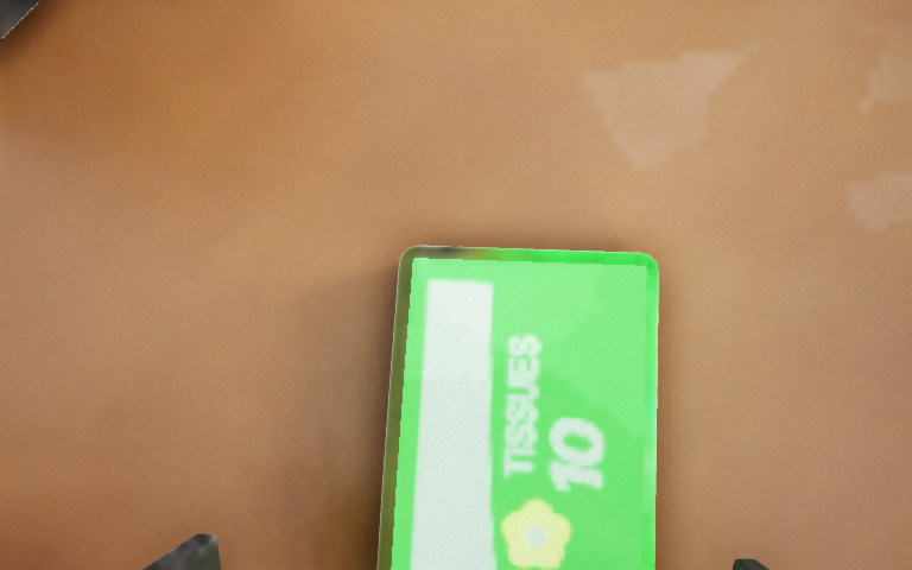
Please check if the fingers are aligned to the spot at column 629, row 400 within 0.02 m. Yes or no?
no
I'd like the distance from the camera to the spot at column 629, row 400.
The camera is 0.125 m from the spot at column 629, row 400.
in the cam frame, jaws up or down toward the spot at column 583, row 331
Up.
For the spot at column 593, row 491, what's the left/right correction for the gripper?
Approximately 0.021 m right.
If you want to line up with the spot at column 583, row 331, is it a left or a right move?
Right, that's it.
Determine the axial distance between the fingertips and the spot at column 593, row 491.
It's 0.017 m.
